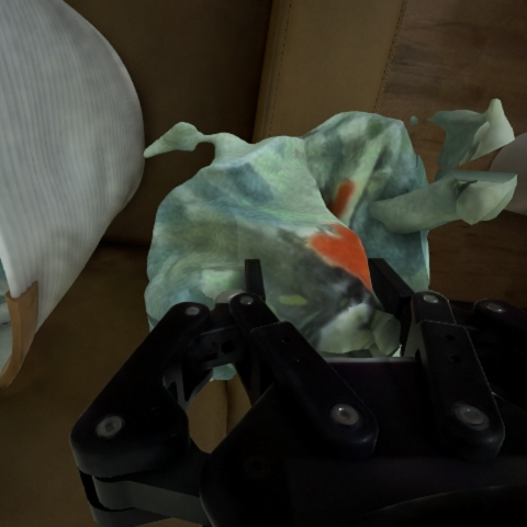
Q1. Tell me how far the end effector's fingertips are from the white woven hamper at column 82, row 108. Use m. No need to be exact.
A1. 0.31 m

